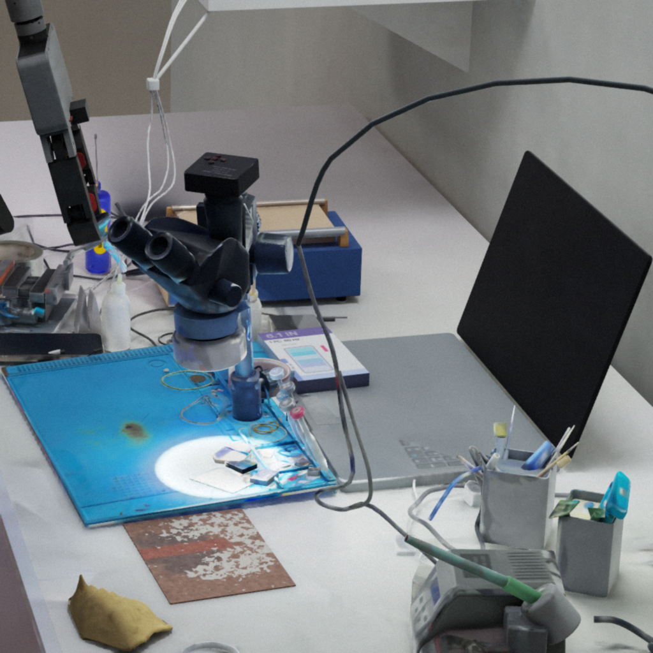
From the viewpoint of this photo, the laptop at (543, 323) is 3.1 m away.
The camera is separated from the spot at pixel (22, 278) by 3.3 m.
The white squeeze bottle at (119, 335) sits 3.2 m from the camera.
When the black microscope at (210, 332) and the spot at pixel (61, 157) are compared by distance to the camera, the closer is the black microscope at (210, 332).
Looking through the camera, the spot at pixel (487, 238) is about 3.8 m away.
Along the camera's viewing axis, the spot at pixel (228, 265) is 2.7 m out.
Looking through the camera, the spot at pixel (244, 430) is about 3.0 m away.
